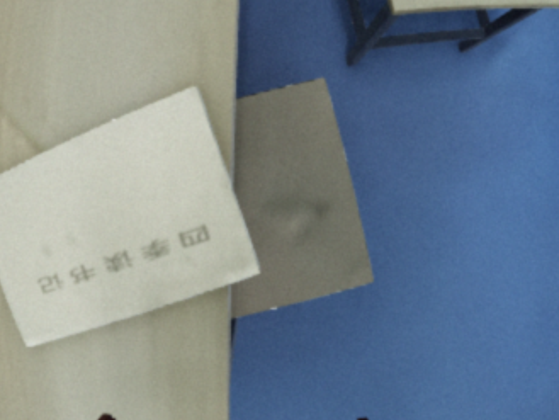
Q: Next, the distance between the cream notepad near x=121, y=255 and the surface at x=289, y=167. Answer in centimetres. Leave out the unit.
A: 33
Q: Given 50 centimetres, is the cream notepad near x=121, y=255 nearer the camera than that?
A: Yes.
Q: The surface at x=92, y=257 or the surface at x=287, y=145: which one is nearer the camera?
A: surface at x=92, y=257
